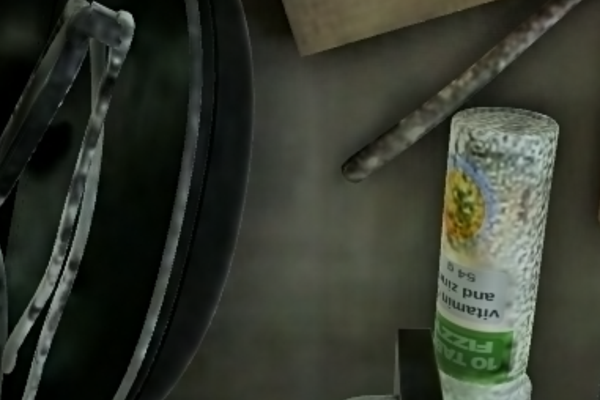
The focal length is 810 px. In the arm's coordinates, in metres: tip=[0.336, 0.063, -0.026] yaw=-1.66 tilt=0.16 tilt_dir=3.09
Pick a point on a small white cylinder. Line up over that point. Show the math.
Small white cylinder: at (485, 270)
Where the gripper would land: (481, 257)
Offset right in the picture ≈ 0.001 m
Offset up in the picture ≈ -0.004 m
Picture right, in the arm's axes = (cos(yaw), sin(yaw)) = (cos(-1.66), sin(-1.66)) = (-0.089, -0.996)
Picture up, in the arm's axes = (-sin(yaw), cos(yaw)) = (0.996, -0.089)
Move = offset right × picture right + offset up × picture up = 0.001 × (-0.089, -0.996) + (-0.004) × (0.996, -0.089) = (-0.004, -0.001) m
New position = tip + move = (0.336, 0.063) + (-0.004, -0.001) = (0.332, 0.062) m
Distance to move = √((-0.004)² + (-0.001)²) = 0.004 m
Already lined up (within 0.02 m)? 0.004 < 0.02, so yes
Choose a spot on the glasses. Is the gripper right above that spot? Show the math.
Glasses: at (115, 29)
Where the gripper would land: (481, 257)
Offset right in the picture ≈ -0.088 m
Offset up in the picture ≈ 0.058 m
Picture right, in the arm's axes = (cos(yaw), sin(yaw)) = (cos(-1.66), sin(-1.66)) = (-0.089, -0.996)
Picture up, in the arm's axes = (-sin(yaw), cos(yaw)) = (0.996, -0.089)
Move = offset right × picture right + offset up × picture up = -0.088 × (-0.089, -0.996) + 0.058 × (0.996, -0.089) = (0.066, 0.082) m
New position = tip + move = (0.336, 0.063) + (0.066, 0.082) = (0.402, 0.145) m
Distance to move = √(0.066² + 0.082²) = 0.105 m
Lined up (within 0.02 m)? 0.105 ≥ 0.02, so no
